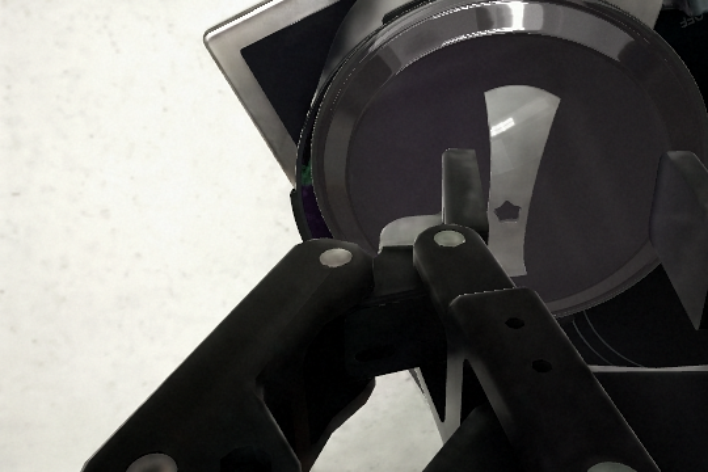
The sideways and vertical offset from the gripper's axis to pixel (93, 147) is 6.4 inches to the left and 1.9 inches down.
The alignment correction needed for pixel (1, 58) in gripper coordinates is 7.4 inches to the left and 0.5 inches down.
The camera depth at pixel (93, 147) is 12.3 inches.
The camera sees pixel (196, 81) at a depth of 11.8 inches.
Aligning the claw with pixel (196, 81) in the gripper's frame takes 4.6 inches to the left and 0.8 inches down.
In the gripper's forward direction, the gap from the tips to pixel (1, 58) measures 5.2 inches.
